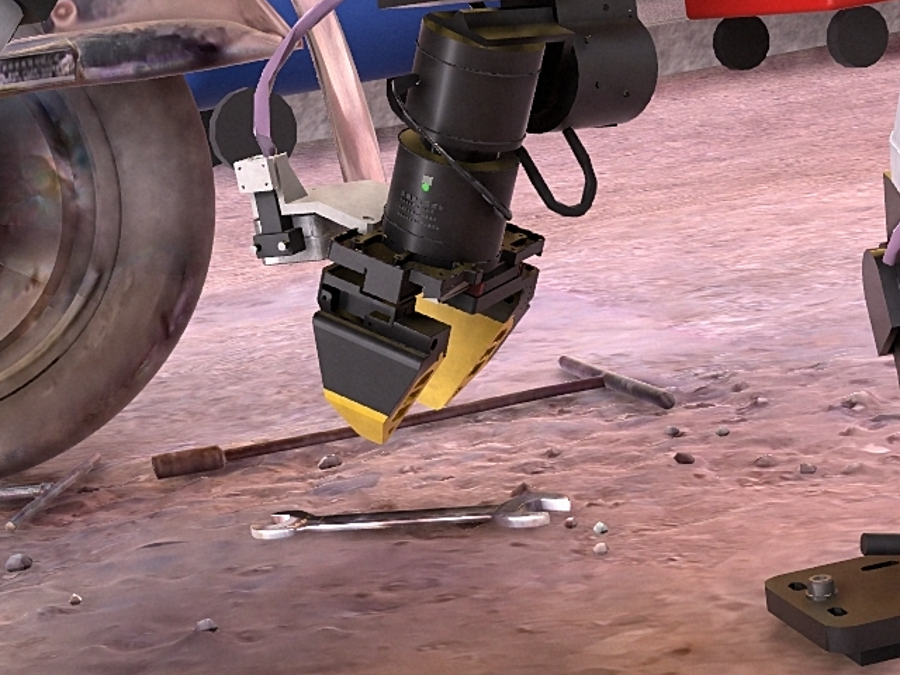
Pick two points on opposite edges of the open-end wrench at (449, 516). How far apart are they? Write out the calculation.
Real size ~ 16.1 cm
Endpoints: (251, 531), (570, 508)
Size in the image = sqrt((570 - 251)**2 + (531 - 508)**2) = 320 px
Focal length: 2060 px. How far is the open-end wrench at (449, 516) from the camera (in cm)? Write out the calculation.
Depth = focal length * real size / size in the image = 2060 * 16.1 / 320 = 103.6 cm
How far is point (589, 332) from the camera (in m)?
1.45
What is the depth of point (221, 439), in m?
1.32
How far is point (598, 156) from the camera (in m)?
2.67
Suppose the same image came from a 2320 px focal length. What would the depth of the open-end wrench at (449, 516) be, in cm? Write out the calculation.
Depth = focal length * real size / size in the image = 2320 * 16.1 / 320 = 116.7 cm
